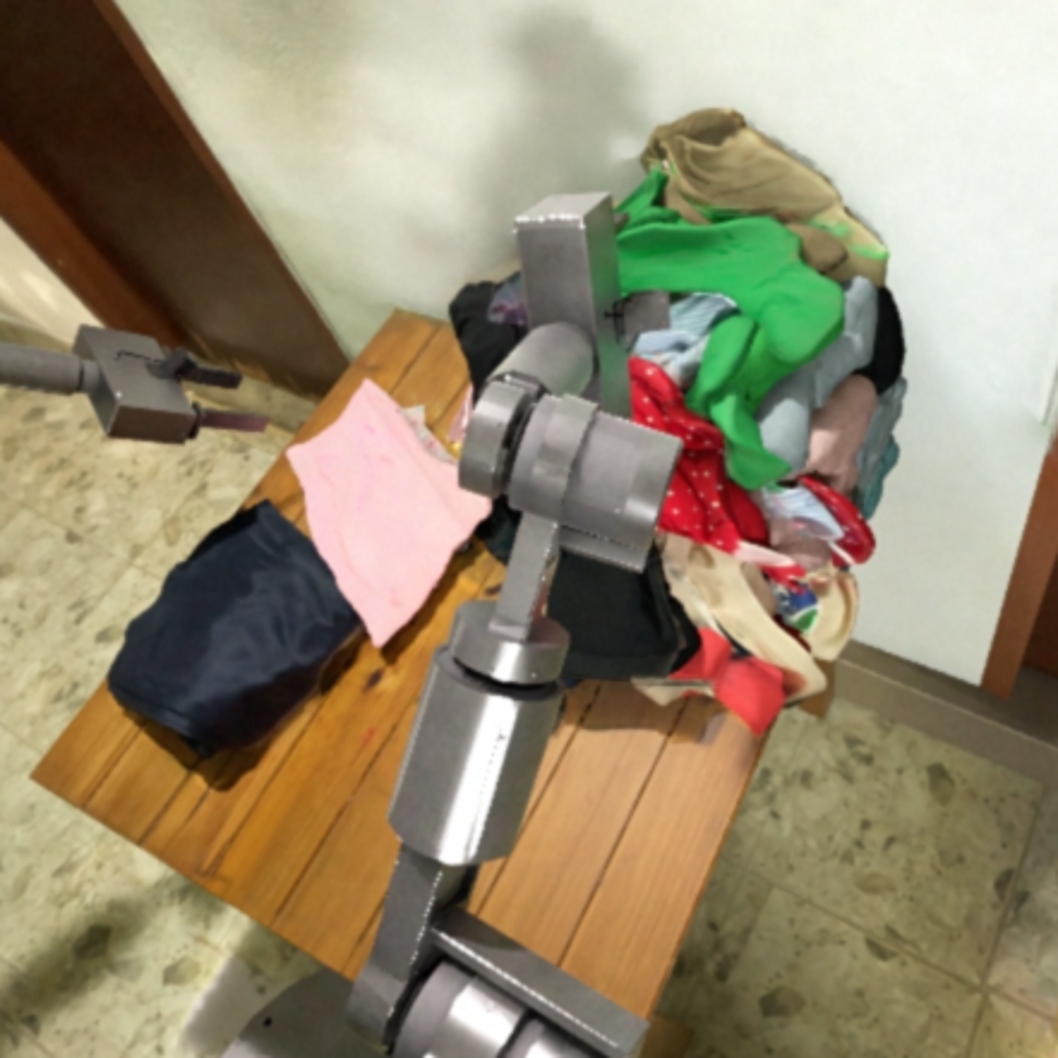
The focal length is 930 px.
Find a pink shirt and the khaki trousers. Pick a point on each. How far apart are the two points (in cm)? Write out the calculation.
Pink shirt: at (416, 526), depth ≈ 114.8 cm
Khaki trousers: at (704, 193), depth ≈ 83.8 cm
Difference across the image ≈ 45.8 cm
Depth difference = 114.8 − 83.8 = 31.0 cm
Total distance = √(difference across the image² + depth difference²) = √(45.8² + 31.0²) = 55.3 cm
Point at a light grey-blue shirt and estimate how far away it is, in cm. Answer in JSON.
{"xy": [792, 404], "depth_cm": 84.5}
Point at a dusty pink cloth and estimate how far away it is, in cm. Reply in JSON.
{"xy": [831, 449], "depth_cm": 86.2}
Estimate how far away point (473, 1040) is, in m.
0.462
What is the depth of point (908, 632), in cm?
157.7
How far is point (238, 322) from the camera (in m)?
2.077
